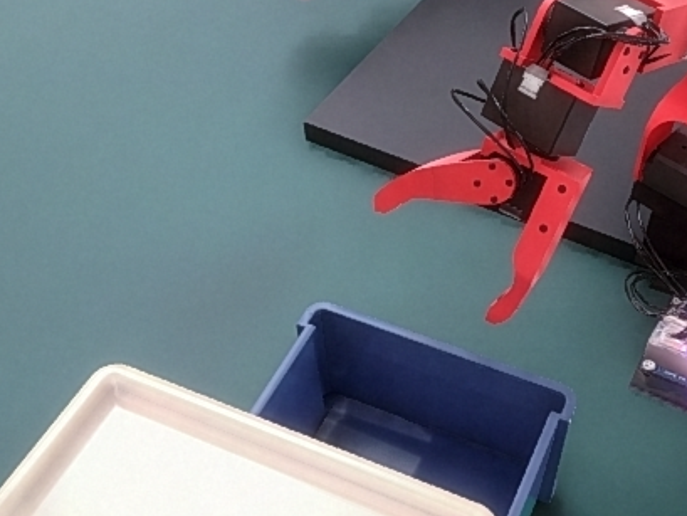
Operator: For this image, determine the depth of the spot at pixel <430, 187>.
[A] 34 cm
[B] 17 cm
[C] 66 cm
Robot: A
Operator: For this image, determine the depth of the spot at pixel <353, 392>.
[A] 23 cm
[B] 44 cm
Robot: B
Operator: Depth-wise, the spot at pixel <466, 365> or the spot at pixel <252, 315>: which comes first?
[A] the spot at pixel <466, 365>
[B] the spot at pixel <252, 315>
Robot: A
Operator: Camera-wise, the spot at pixel <524, 405> or the spot at pixel <587, 222>, which is closer?
[A] the spot at pixel <524, 405>
[B] the spot at pixel <587, 222>
Robot: A
